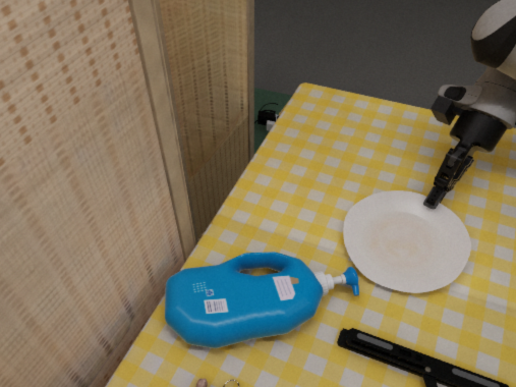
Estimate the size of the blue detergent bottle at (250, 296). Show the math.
Physical size ≈ 24.3 cm
Endpoints: (164, 314), (319, 282)
Size in pixels = √((319 − 164)² + (314 − 282)²) = 158 px
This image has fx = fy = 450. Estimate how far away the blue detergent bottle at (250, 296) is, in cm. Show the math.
Distance from the camera = focal length × physical size / size in pixels = 450 × 24.3 / 158 = 69.2 cm
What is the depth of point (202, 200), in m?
1.555
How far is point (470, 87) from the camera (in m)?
0.753
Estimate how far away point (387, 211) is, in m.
0.827
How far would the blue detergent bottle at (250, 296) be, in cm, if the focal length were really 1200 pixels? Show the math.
Distance from the camera = focal length × physical size / size in pixels = 1200 × 24.3 / 158 = 184.6 cm
